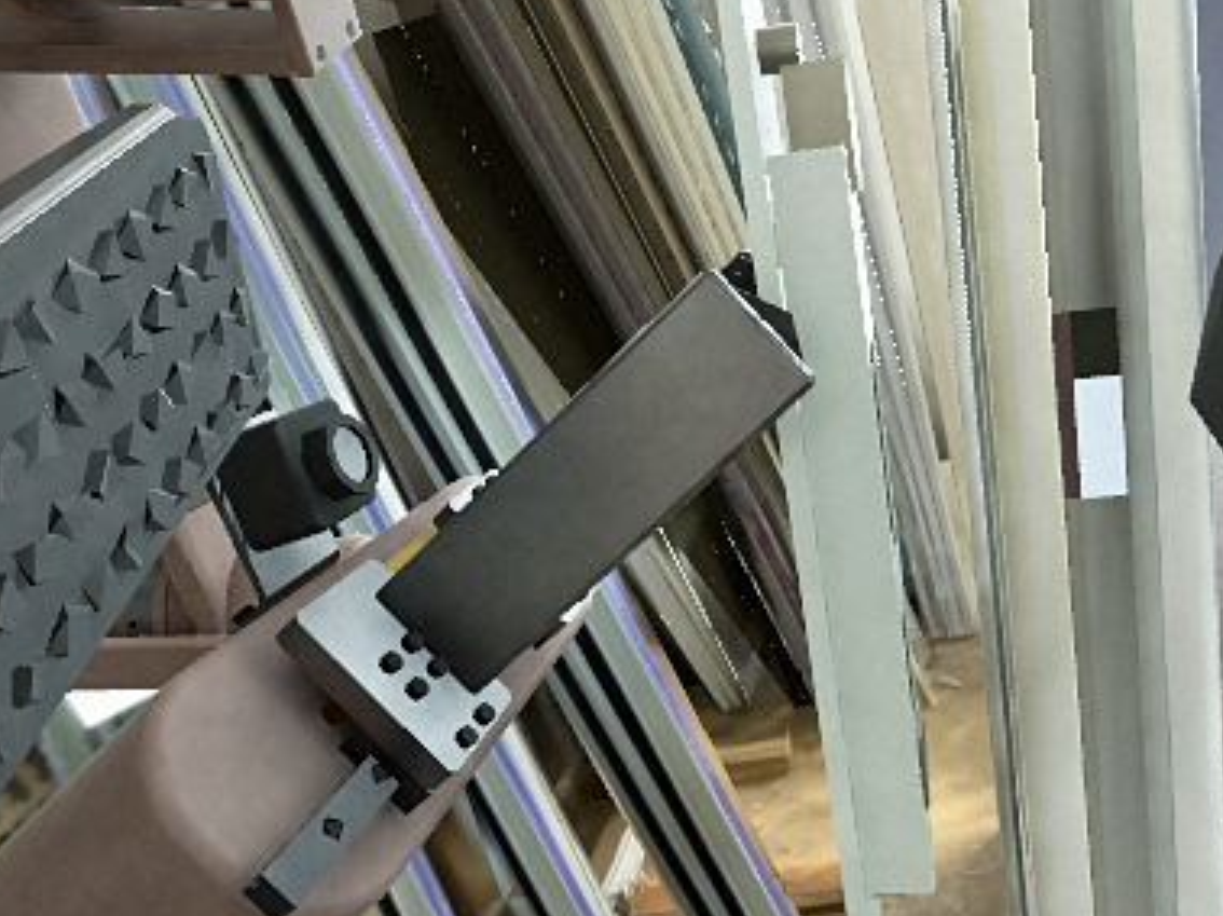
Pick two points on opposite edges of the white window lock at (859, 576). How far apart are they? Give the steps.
Physical size: about 16.3 cm
Endpoints: (781, 23), (905, 896)
Size in the image = sqrt((905 - 781)^2 + (896 - 23)^2) = 882 px
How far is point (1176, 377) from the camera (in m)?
0.16
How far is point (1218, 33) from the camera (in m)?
0.19
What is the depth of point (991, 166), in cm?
15.4
